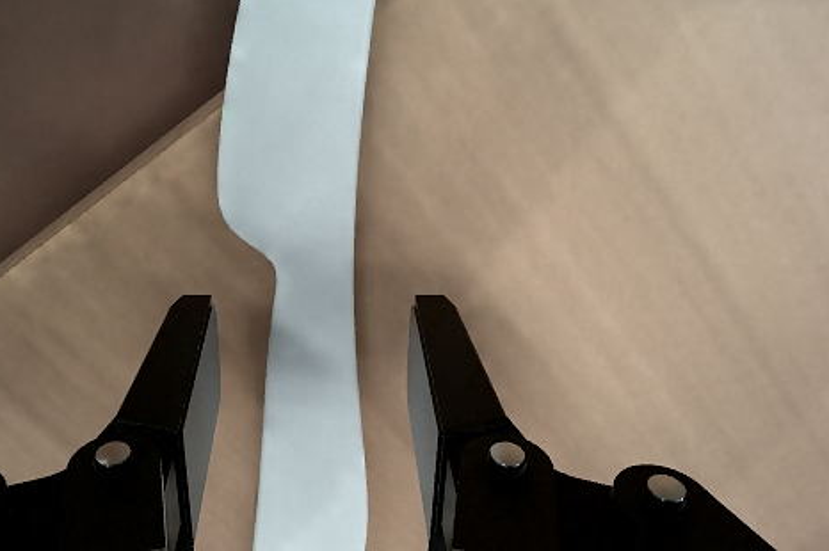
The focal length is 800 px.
Operator: Gripper frame: the spot at x=221, y=477's up/down offset from the tool axis?
Robot: Down 44 mm.
Operator: Does reaching the spot at x=91, y=116 mean moving the hand left or right?
Robot: Left.
Operator: In the image, to point at the spot at x=91, y=116, up or down for the end effector?
Robot: Up.
Operator: Moving forward 10 mm along where it's aimed, does the hand stay short of the spot at x=91, y=116? (Y/N)
Robot: Y.
